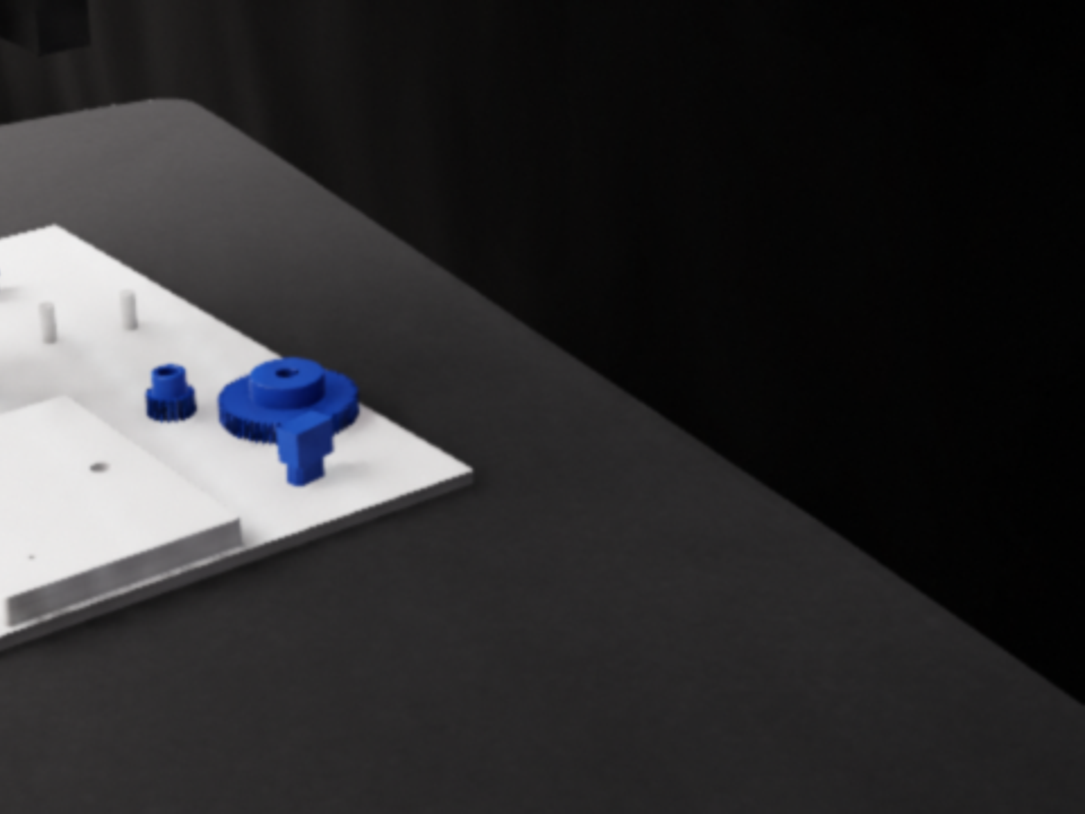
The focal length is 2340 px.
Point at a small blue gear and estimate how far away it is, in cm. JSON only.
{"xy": [172, 401], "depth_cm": 103.5}
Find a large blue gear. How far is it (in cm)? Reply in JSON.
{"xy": [301, 380], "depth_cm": 102.4}
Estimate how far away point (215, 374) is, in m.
1.085
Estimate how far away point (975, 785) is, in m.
0.772
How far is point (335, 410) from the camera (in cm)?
102.0
